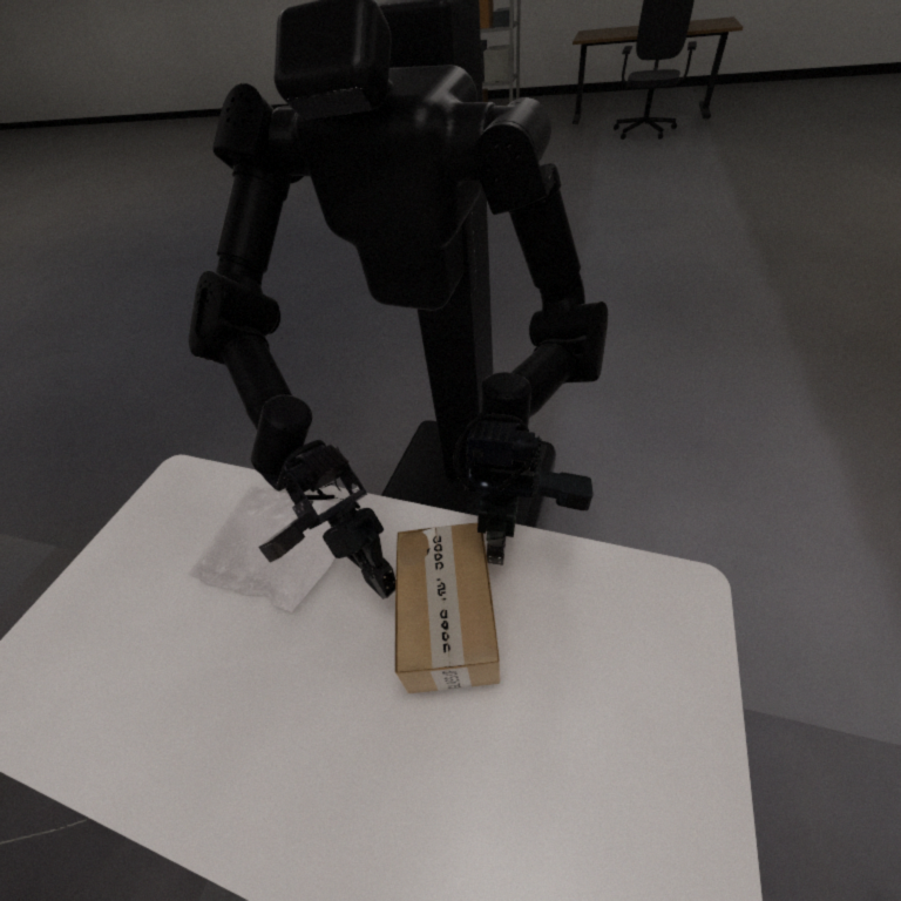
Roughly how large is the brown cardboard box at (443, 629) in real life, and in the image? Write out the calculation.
Real size ≈ 23.9 cm
Edge pixels: (432, 528), (450, 689)
Size in the image = √((450 − 432)² + (689 − 528)²) = 162 px
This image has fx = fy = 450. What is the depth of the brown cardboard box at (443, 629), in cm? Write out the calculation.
Depth = focal length × real size ÷ size in the image = 450 × 23.9 ÷ 162 = 66.4 cm
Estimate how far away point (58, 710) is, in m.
0.716
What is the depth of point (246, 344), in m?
0.750
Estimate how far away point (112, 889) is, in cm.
116.5
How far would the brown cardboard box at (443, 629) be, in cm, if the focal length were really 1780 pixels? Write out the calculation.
Depth = focal length × real size ÷ size in the image = 1780 × 23.9 ÷ 162 = 262.6 cm
